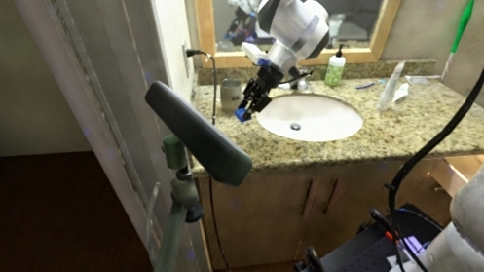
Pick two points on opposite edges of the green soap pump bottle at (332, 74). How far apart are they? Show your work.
Actual span: about 12.6 cm
Edge pixels: (330, 86), (337, 58)
Apparent span = sqrt((337 - 330)^2 + (86 - 58)^2) = 29 px
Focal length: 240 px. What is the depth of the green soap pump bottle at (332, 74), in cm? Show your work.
Depth = focal length * actual span / apparent span = 240 * 12.6 / 29 = 104.3 cm
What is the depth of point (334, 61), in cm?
106.0
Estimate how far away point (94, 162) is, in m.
1.909
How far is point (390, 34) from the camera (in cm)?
109.2
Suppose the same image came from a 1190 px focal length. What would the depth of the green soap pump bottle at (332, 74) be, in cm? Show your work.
Depth = focal length * actual span / apparent span = 1190 * 12.6 / 29 = 517.0 cm
